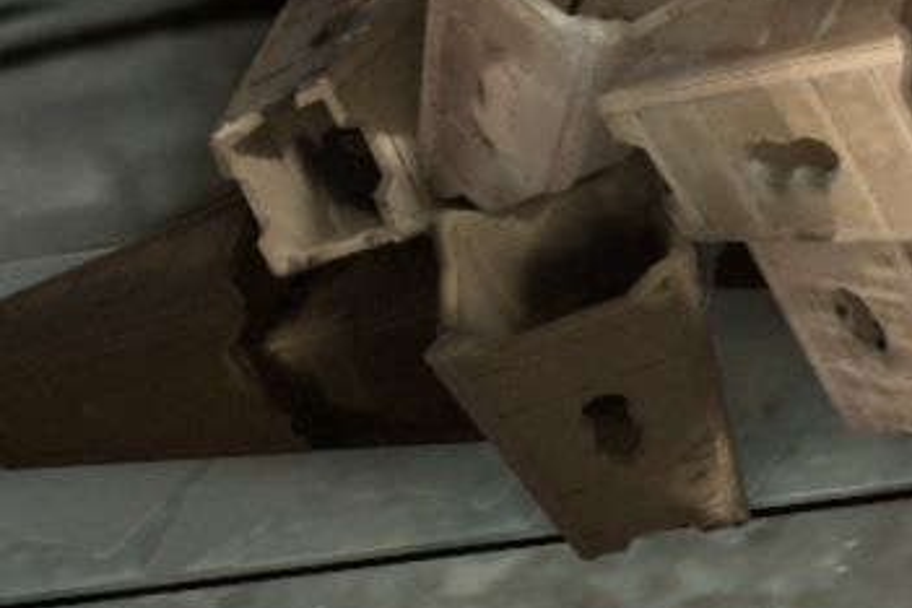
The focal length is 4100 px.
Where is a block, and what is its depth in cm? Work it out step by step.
Location: (549, 354)
Edge pixels: (537, 195), (619, 552)
Span in pixels = sqrt((619 - 537)**2 + (552 - 195)**2) = 366 px
True span ~ 13.2 cm
Distance from the camera = focal length * true span / span in pixels = 4100 * 13.2 / 366 = 147.9 cm
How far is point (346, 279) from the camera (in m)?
1.545
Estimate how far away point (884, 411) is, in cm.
148.3
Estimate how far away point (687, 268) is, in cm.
139.2
